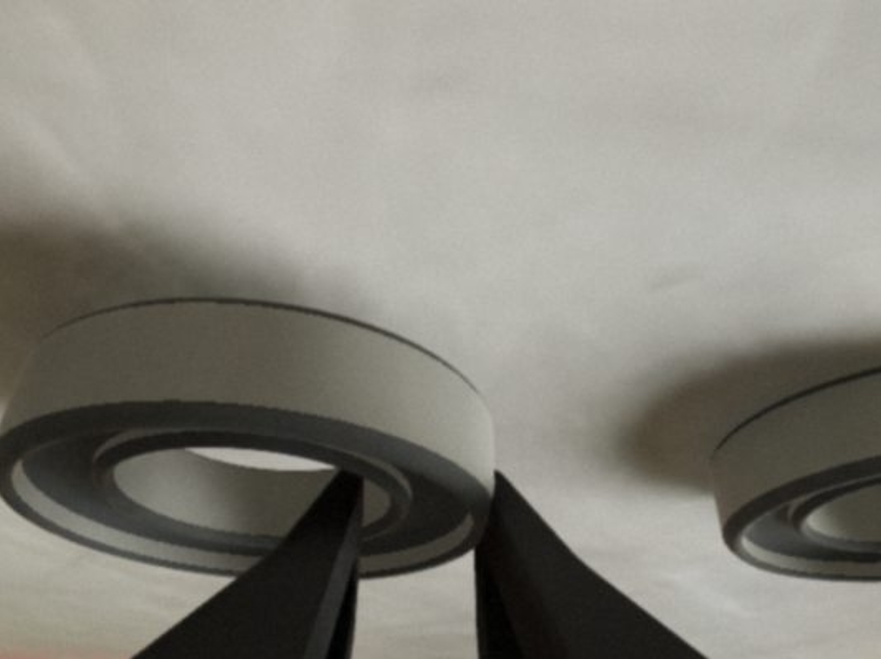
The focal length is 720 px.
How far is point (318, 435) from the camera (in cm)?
8.1
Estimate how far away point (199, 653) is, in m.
0.06
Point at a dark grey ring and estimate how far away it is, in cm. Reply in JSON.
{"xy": [326, 377], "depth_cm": 8.4}
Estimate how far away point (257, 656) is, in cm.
6.1
